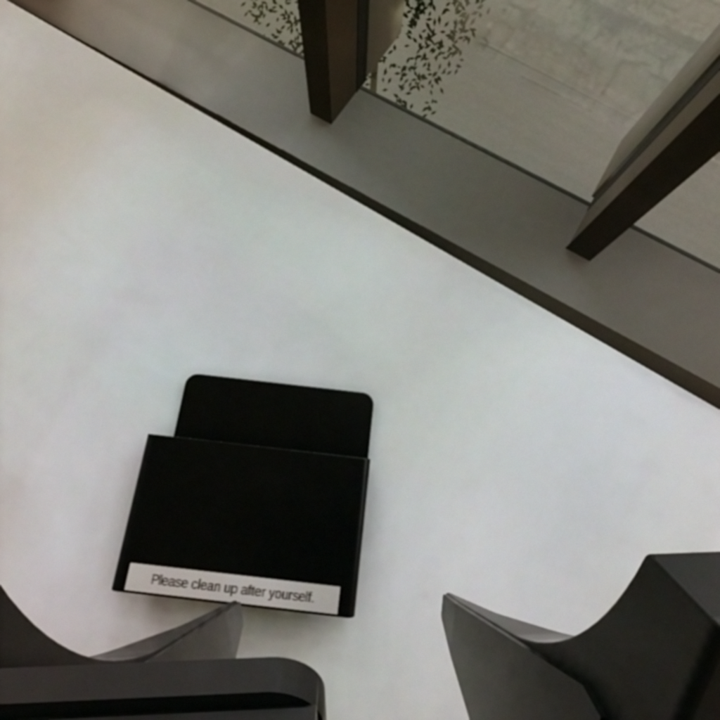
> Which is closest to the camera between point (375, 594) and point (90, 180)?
point (375, 594)
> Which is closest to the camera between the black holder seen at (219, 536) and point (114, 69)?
black holder seen at (219, 536)
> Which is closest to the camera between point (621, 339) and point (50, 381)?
point (50, 381)
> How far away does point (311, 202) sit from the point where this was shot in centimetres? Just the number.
30.7
